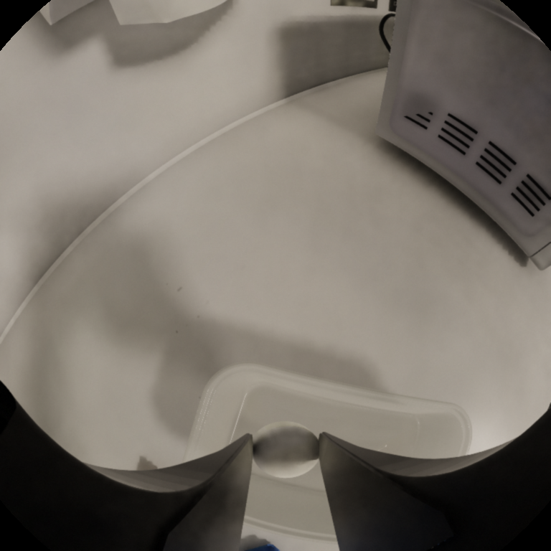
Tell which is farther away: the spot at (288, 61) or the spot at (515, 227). the spot at (288, 61)
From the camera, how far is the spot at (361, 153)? 27.3 cm
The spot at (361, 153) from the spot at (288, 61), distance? 19.6 cm
